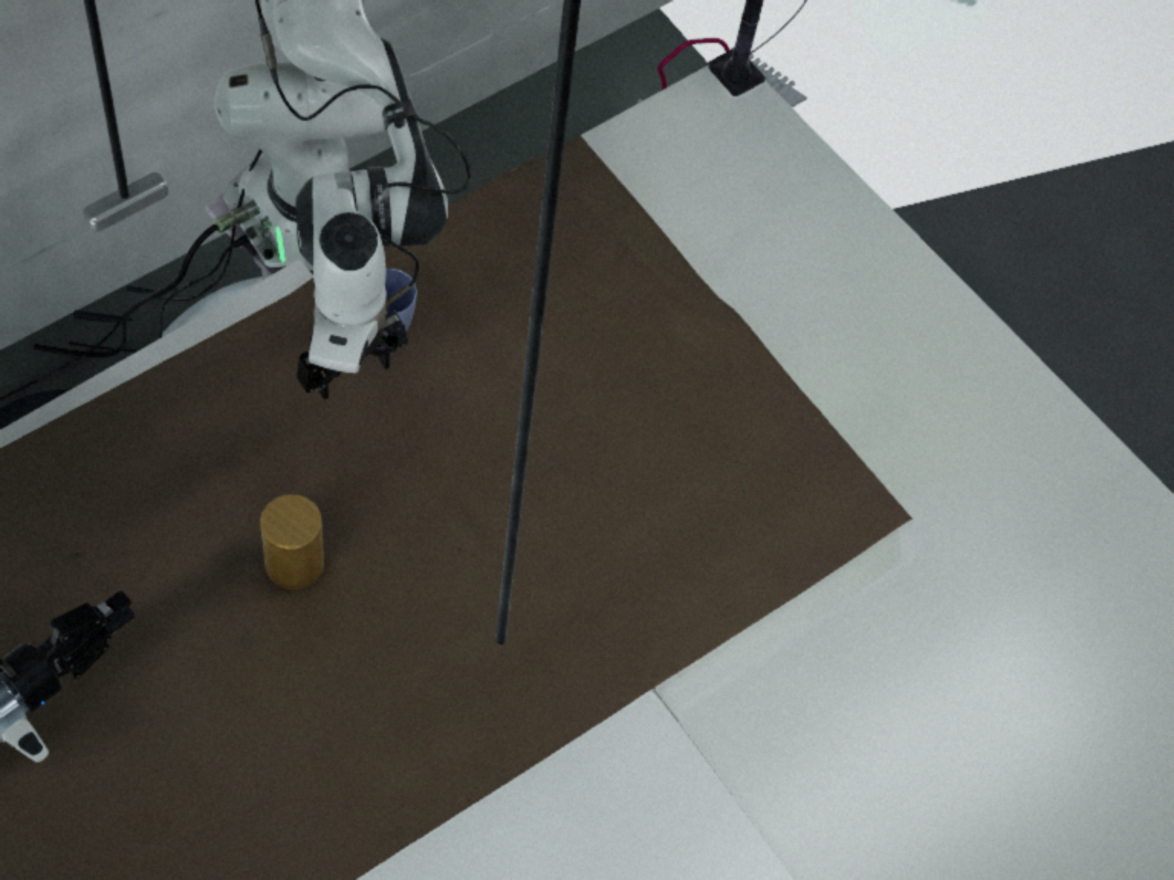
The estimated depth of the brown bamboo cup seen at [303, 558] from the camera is 2.96 m.
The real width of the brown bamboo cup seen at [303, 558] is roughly 0.08 m.
